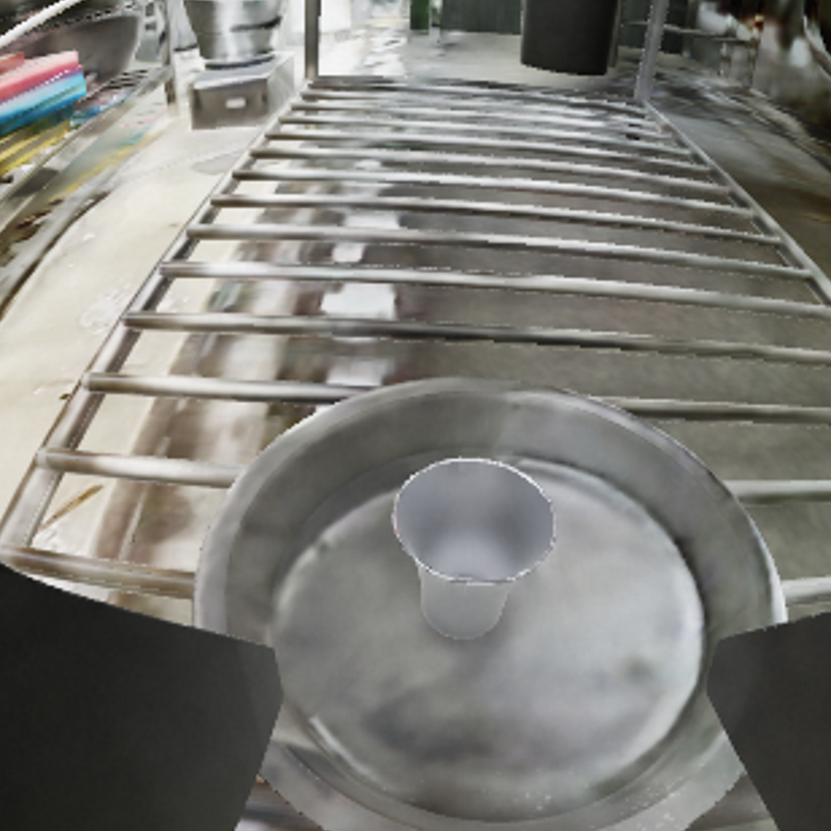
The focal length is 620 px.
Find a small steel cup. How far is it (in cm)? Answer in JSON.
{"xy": [500, 508], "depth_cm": 26.3}
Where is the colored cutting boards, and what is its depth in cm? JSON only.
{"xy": [17, 157], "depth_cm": 69.9}
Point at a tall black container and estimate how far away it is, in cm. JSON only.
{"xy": [581, 22], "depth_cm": 165.7}
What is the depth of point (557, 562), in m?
0.305
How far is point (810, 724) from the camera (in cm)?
6.2
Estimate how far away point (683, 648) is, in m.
0.267
